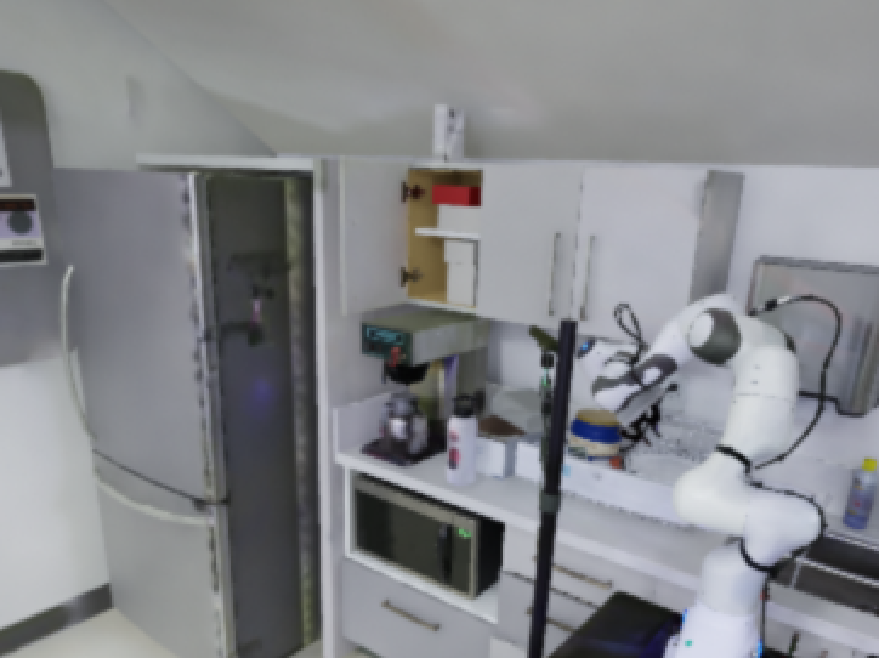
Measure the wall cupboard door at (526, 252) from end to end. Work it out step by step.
Real span ~ 45.4 cm
Opposite edges: (520, 322), (534, 165)
Span in pixels = sqrt((534 - 520)**2 + (322 - 165)**2) = 158 px
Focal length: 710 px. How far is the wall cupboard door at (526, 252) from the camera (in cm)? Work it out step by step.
Distance from the camera = focal length * real span / span in pixels = 710 * 45.4 / 158 = 204.0 cm
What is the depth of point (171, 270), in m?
2.05
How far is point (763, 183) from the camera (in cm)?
198.7
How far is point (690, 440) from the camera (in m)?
2.29
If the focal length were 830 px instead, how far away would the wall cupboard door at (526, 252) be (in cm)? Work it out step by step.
Distance from the camera = focal length * real span / span in pixels = 830 * 45.4 / 158 = 238.5 cm
